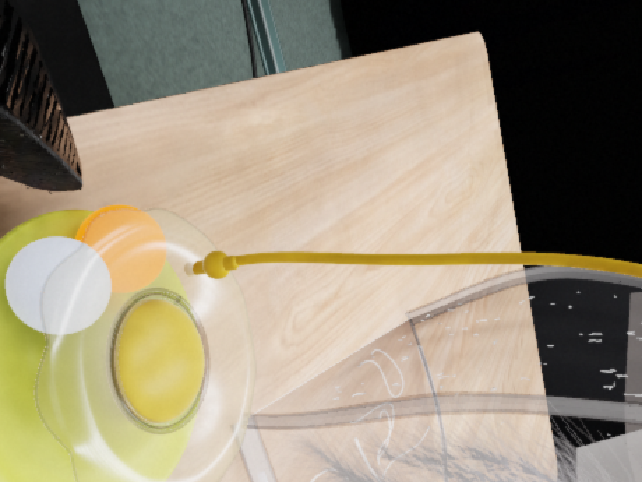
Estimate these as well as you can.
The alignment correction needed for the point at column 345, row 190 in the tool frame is 46 millimetres to the right and 103 millimetres up.
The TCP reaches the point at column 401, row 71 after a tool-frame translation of 78 millimetres to the right, 220 millimetres up and 328 millimetres forward.
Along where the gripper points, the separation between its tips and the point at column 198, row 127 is 91 millimetres.
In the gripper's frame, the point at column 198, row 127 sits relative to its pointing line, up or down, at 100 millimetres up.
